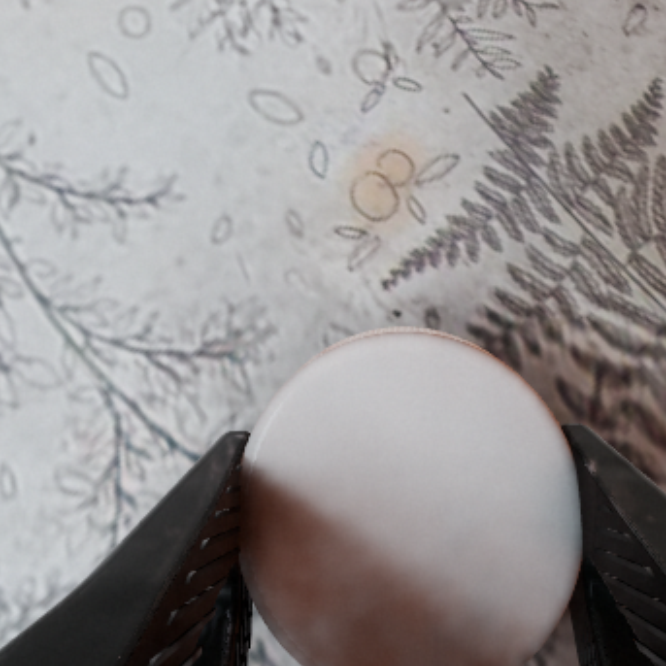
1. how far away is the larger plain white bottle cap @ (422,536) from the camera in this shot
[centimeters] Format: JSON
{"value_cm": 8.7}
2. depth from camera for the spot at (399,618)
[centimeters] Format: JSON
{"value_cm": 8.8}
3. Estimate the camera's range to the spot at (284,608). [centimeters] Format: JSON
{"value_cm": 8.9}
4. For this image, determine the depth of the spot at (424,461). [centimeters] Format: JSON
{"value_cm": 8.7}
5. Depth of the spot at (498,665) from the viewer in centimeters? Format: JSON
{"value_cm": 8.7}
